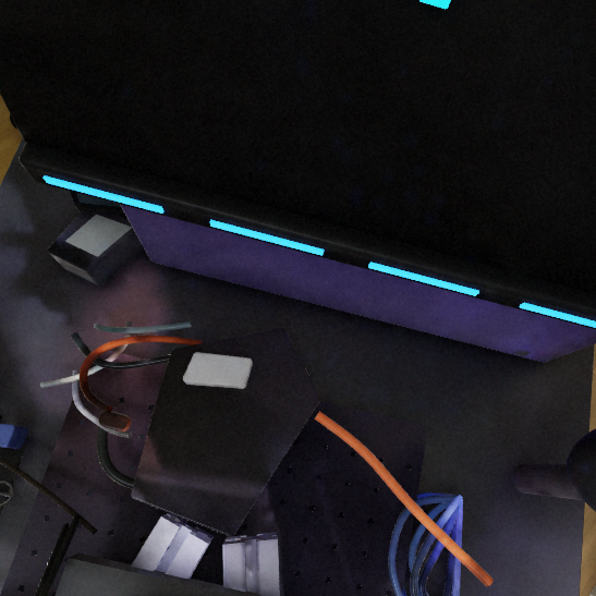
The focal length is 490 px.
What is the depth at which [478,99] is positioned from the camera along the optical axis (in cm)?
23.4

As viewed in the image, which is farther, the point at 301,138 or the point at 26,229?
the point at 26,229

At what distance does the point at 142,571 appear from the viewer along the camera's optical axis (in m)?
0.331

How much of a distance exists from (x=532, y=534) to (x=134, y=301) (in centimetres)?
41.8

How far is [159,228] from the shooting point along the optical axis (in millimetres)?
389

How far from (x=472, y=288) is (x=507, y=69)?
156 mm

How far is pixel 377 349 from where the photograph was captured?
457mm

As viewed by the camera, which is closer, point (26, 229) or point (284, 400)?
point (284, 400)

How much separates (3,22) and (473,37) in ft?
0.757

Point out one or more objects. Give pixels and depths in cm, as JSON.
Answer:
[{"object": "power supply brick", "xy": [94, 240], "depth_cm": 43.4}]

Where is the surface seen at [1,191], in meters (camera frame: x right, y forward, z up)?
(-0.280, 0.487, 0.100)

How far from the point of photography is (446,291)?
36.5 cm

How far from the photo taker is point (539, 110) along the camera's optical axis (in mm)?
231

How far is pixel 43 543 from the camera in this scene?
1.234 ft

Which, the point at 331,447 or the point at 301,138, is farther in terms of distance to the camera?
the point at 331,447

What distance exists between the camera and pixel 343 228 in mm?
335

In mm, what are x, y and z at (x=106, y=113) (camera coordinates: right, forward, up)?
(-112, 300, 107)

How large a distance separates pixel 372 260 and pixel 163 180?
15.1 centimetres
